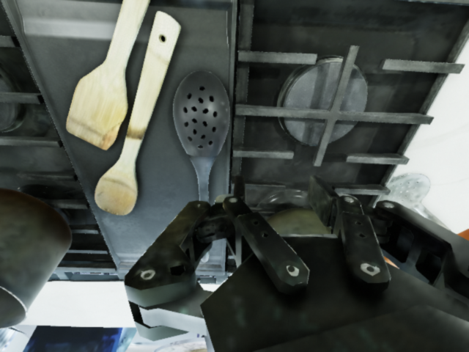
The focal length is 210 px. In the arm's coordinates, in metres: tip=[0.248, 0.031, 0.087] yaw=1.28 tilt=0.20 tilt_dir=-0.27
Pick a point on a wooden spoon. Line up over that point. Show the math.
Wooden spoon: pixel (118, 196)
Where the gripper would land: (255, 113)
Gap right in the picture ≈ -0.221 m
Gap up in the picture ≈ -0.114 m
Picture right, in the arm's axes = (cos(yaw), sin(yaw)) = (cos(1.28), sin(1.28)) = (0.287, 0.958)
Picture up, in the arm's axes = (-sin(yaw), cos(yaw)) = (-0.958, 0.287)
Move = gap right × picture right + gap up × picture up = -0.221 × (0.287, 0.958) + (-0.114) × (-0.958, 0.287) = (0.046, -0.244) m
Goal = tip + move = (0.248, 0.031) + (0.046, -0.244) = (0.294, -0.213) m
Distance to move = √(0.046² + (-0.244)²) = 0.248 m
Lined up to begin with (within 0.02 m)? 0.248 ≥ 0.02, so no
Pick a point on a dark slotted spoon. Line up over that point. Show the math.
Dark slotted spoon: pixel (196, 152)
Where the gripper would land: (255, 113)
Gap right in the picture ≈ -0.081 m
Gap up in the picture ≈ -0.022 m
Picture right, in the arm's axes = (cos(yaw), sin(yaw)) = (cos(1.28), sin(1.28)) = (0.287, 0.958)
Picture up, in the arm's axes = (-sin(yaw), cos(yaw)) = (-0.958, 0.287)
Move = gap right × picture right + gap up × picture up = -0.081 × (0.287, 0.958) + (-0.022) × (-0.958, 0.287) = (-0.002, -0.084) m
Goal = tip + move = (0.248, 0.031) + (-0.002, -0.084) = (0.246, -0.053) m
Distance to move = √((-0.002)² + (-0.084)²) = 0.084 m
Lined up to begin with (within 0.02 m)? 0.084 ≥ 0.02, so no
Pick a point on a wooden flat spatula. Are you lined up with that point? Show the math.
Wooden flat spatula: pixel (102, 108)
Where the gripper would land: (255, 113)
Gap right in the picture ≈ -0.194 m
Gap up in the picture ≈ 0.027 m
Picture right, in the arm's axes = (cos(yaw), sin(yaw)) = (cos(1.28), sin(1.28)) = (0.287, 0.958)
Picture up, in the arm's axes = (-sin(yaw), cos(yaw)) = (-0.958, 0.287)
Move = gap right × picture right + gap up × picture up = -0.194 × (0.287, 0.958) + 0.027 × (-0.958, 0.287) = (-0.082, -0.178) m
Goal = tip + move = (0.248, 0.031) + (-0.082, -0.178) = (0.166, -0.147) m
Distance to move = √((-0.082)² + (-0.178)²) = 0.196 m
Lined up (within 0.02 m)? 0.196 ≥ 0.02, so no
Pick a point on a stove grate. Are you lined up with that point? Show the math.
Stove grate: pixel (446, 70)
Where the gripper would land: (255, 113)
Gap right in the picture ≈ 0.207 m
Gap up in the picture ≈ 0.063 m
Picture right, in the arm's axes = (cos(yaw), sin(yaw)) = (cos(1.28), sin(1.28)) = (0.287, 0.958)
Picture up, in the arm's axes = (-sin(yaw), cos(yaw)) = (-0.958, 0.287)
Move = gap right × picture right + gap up × picture up = 0.207 × (0.287, 0.958) + 0.063 × (-0.958, 0.287) = (-0.001, 0.216) m
Goal = tip + move = (0.248, 0.031) + (-0.001, 0.216) = (0.247, 0.247) m
Distance to move = √((-0.001)² + 0.216²) = 0.216 m
Lined up (within 0.02 m)? 0.216 ≥ 0.02, so no
